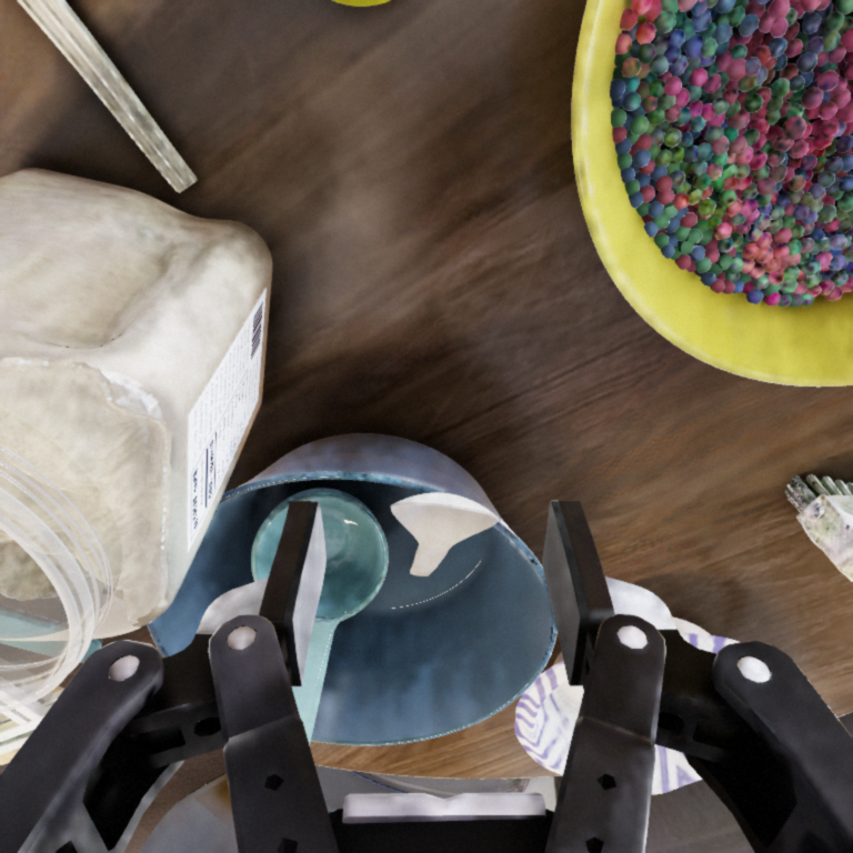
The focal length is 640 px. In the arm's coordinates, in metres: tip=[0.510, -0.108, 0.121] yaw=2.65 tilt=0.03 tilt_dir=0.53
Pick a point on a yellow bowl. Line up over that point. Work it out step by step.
Yellow bowl: at (800, 331)
Where the gripper would land: (435, 316)
Offset right in the image ≈ 0.122 m
Offset up in the image ≈ 0.016 m (measured in the arm's xy plane; from this camera angle, the point appears below the landing spot)
Image right, in the arm's axes = (cos(yaw), sin(yaw)) = (cos(2.65), sin(2.65)) = (-0.882, 0.472)
Image up, in the arm's axes = (-sin(yaw), cos(yaw)) = (-0.472, -0.882)
Move = offset right × image right + offset up × image up = 0.122 × (-0.882, 0.472) + 0.016 × (-0.472, -0.882) = (-0.115, 0.043) m
New position = tip + move = (0.510, -0.108) + (-0.115, 0.043) = (0.395, -0.065) m
Distance to move = √((-0.115)² + 0.043²) = 0.123 m
Lined up to begin with (within 0.02 m)? 0.123 ≥ 0.02, so no
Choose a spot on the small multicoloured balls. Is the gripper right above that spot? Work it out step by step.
Small multicoloured balls: at (793, 194)
Where the gripper would land: (435, 316)
Offset right in the image ≈ 0.114 m
Offset up in the image ≈ 0.056 m
Image right, in the arm's axes = (cos(yaw), sin(yaw)) = (cos(2.65), sin(2.65)) = (-0.882, 0.472)
Image up, in the arm's axes = (-sin(yaw), cos(yaw)) = (-0.472, -0.882)
Move = offset right × image right + offset up × image up = 0.114 × (-0.882, 0.472) + 0.056 × (-0.472, -0.882) = (-0.127, 0.004) m
New position = tip + move = (0.510, -0.108) + (-0.127, 0.004) = (0.383, -0.104) m
Distance to move = √((-0.127)² + 0.004²) = 0.127 m
Lined up (within 0.02 m)? 0.127 ≥ 0.02, so no
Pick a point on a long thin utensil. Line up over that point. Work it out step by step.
Long thin utensil: at (76, 48)
Where the gripper would land: (435, 316)
Offset right in the image ≈ -0.117 m
Offset up in the image ≈ 0.096 m
Image right, in the arm's axes = (cos(yaw), sin(yaw)) = (cos(2.65), sin(2.65)) = (-0.882, 0.472)
Image up, in the arm's axes = (-sin(yaw), cos(yaw)) = (-0.472, -0.882)
Move = offset right × image right + offset up × image up = -0.117 × (-0.882, 0.472) + 0.096 × (-0.472, -0.882) = (0.058, -0.140) m
New position = tip + move = (0.510, -0.108) + (0.058, -0.140) = (0.568, -0.248) m
Distance to move = √(0.058² + (-0.140)²) = 0.152 m
Lined up to begin with (within 0.02 m)? 0.152 ≥ 0.02, so no
